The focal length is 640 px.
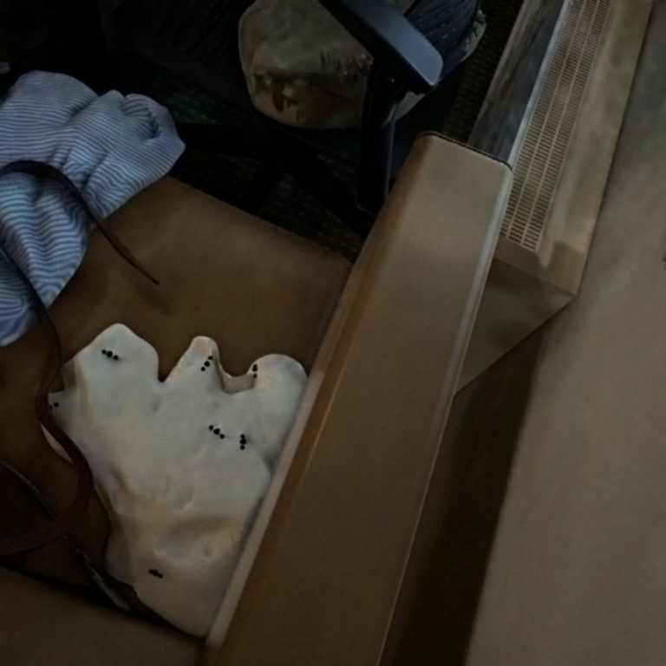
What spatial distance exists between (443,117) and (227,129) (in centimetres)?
46.0

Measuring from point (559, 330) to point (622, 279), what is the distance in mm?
110

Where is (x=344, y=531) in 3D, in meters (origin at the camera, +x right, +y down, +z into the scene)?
(0.008, 0.141, 0.457)

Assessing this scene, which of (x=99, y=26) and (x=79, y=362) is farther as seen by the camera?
(x=99, y=26)

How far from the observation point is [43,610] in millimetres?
486

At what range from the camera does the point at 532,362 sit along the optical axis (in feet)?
2.410

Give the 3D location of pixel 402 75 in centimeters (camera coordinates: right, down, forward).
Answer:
(6.9, -25.3, 63.0)

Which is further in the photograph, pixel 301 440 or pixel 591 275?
pixel 591 275

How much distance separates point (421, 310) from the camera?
540mm

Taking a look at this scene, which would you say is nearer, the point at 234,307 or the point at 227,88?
the point at 234,307

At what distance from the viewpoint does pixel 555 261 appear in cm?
69.7

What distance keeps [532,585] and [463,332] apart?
0.209 meters

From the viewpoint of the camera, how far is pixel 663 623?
350mm

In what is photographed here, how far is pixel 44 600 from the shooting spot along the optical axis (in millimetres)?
513

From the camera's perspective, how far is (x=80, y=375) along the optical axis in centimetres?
66.7

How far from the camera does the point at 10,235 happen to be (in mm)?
683

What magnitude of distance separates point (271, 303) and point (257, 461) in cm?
24.0
